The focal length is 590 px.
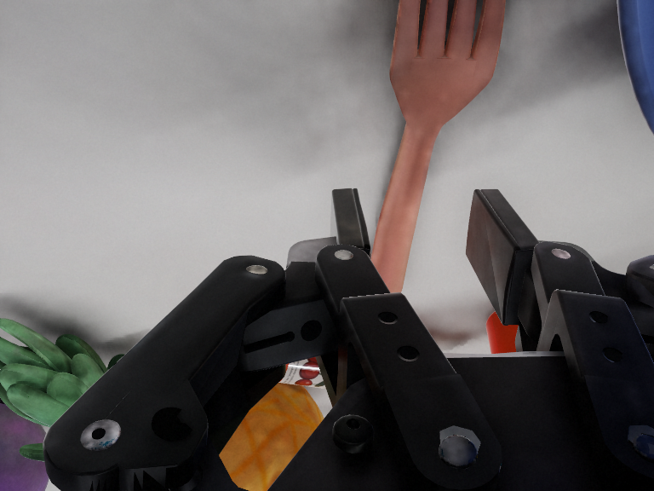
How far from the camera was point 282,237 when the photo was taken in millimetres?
218

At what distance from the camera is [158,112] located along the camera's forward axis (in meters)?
0.169

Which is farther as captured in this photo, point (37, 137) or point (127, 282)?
point (127, 282)

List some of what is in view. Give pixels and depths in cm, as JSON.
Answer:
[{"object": "pink fork", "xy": [446, 84], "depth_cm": 14.4}]

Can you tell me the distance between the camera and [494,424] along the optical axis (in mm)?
87

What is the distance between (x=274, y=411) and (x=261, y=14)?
0.622 feet

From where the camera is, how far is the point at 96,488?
7.7 centimetres

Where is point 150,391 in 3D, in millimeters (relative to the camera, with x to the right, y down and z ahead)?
(-27, 22, 90)

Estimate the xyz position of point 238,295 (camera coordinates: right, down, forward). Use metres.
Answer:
(-0.017, 0.010, 0.113)

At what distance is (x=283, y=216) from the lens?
0.681 feet

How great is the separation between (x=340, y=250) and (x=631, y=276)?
62mm

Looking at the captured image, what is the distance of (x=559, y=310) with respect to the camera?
0.103m

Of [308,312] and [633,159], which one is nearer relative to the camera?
[308,312]

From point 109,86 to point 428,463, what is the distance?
0.440ft

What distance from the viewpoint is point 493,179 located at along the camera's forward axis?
19.4 centimetres

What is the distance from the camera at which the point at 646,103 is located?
119mm

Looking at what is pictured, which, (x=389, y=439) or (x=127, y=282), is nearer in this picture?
(x=389, y=439)

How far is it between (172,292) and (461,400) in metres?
0.185
